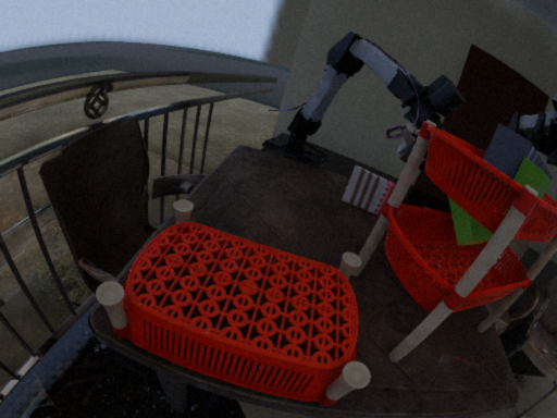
**Depth estimate for the white leg at (407, 345), please. [inches]**
About 12.2 in

**The brown plastic chair at (95, 233) and the point at (144, 345): which is further from the camera?**
The brown plastic chair at (95, 233)

**how far away is the point at (73, 292) from the camera in this shot
[inches]**
About 48.4 in

**Of the point at (403, 242) and the point at (82, 402), which is a longer way from the camera?**
The point at (82, 402)

**How far away from the viewer does the point at (181, 311) sit (inches)?**
About 10.2 in

**For this photo, is the point at (445, 261) or the point at (465, 152) closer to the camera?**
The point at (465, 152)

**Next, the distance between the white leg at (407, 345) and the point at (82, 402). [inches]**
About 37.5 in

